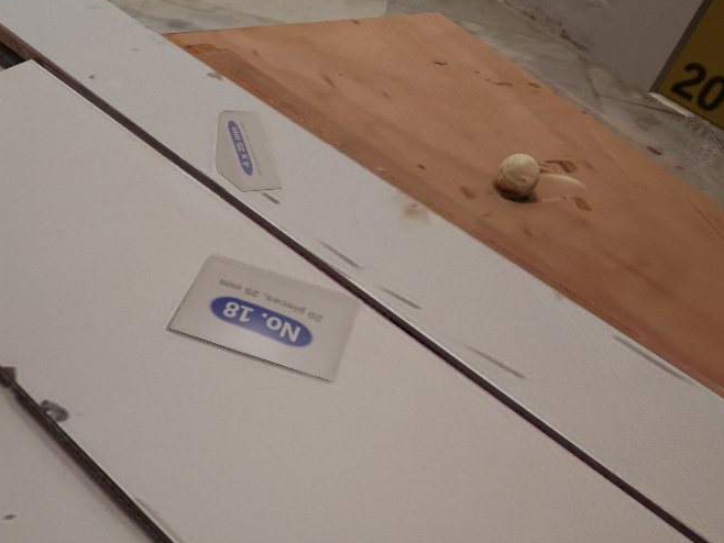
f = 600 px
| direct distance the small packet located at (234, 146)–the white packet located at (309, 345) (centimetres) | 21.4 |
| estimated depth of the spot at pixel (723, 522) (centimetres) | 37.2 |
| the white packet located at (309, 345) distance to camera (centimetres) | 40.8 |
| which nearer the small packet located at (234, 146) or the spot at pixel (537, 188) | small packet located at (234, 146) |
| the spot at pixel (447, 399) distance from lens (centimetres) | 39.9 |
